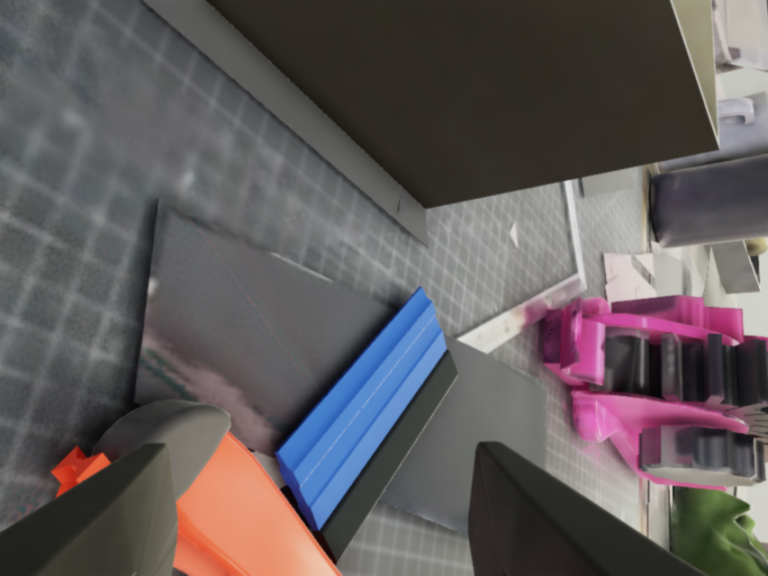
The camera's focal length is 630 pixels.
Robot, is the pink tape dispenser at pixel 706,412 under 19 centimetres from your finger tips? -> No
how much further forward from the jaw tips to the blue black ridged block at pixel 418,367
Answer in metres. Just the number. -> 0.14
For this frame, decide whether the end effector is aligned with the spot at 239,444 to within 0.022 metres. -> No
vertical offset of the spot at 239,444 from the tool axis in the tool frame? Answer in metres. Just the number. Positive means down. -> 0.04
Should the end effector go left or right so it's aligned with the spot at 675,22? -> right
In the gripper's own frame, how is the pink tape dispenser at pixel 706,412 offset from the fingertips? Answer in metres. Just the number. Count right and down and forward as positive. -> [0.21, 0.15, 0.24]
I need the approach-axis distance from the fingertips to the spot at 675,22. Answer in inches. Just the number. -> 4
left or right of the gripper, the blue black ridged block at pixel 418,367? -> right
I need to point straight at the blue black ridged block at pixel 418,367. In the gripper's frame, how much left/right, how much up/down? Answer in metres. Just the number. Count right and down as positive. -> [0.03, 0.07]
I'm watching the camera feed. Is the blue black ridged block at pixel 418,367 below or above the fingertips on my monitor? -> Above
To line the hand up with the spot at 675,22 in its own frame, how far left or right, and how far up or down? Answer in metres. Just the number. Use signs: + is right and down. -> [0.09, -0.05]
